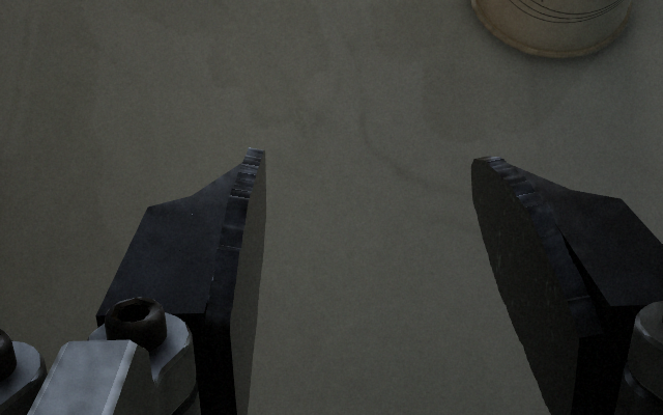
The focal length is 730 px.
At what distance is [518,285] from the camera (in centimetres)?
10.1

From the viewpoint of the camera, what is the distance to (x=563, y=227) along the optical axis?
9.1cm

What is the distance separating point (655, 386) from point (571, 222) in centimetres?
2.8

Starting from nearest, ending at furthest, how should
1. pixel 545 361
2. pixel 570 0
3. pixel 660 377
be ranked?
pixel 660 377
pixel 545 361
pixel 570 0

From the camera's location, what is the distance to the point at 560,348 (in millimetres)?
84

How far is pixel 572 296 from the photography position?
3.22 inches

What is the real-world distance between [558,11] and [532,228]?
9.10 inches

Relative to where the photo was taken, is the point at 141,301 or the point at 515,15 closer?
the point at 141,301

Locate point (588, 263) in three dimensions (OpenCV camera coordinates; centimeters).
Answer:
(2.9, 0.6, 8.3)

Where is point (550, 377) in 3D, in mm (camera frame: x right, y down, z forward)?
(26, 20, 88)

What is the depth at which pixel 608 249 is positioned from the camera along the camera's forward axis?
86 mm

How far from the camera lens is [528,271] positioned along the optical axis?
0.10m

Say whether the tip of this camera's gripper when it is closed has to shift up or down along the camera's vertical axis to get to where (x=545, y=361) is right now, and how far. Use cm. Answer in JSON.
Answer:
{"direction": "down", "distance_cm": 2.5}

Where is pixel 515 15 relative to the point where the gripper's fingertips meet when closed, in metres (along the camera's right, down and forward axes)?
(0.071, -0.075, 0.177)

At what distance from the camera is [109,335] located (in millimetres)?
66

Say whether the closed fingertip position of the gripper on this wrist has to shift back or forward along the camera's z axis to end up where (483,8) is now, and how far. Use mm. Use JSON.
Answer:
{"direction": "forward", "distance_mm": 192}

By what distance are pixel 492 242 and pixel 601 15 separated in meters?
0.22

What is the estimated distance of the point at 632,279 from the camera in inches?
3.14

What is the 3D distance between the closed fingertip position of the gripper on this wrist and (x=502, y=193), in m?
0.03

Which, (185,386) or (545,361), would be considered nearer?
(185,386)

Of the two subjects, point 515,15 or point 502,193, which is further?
point 515,15

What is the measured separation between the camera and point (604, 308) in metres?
0.08

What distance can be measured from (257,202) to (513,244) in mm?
38

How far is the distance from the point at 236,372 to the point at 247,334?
12 millimetres

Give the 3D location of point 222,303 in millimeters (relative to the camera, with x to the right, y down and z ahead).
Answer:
(-12, 10, 78)

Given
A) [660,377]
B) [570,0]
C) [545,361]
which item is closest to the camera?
[660,377]
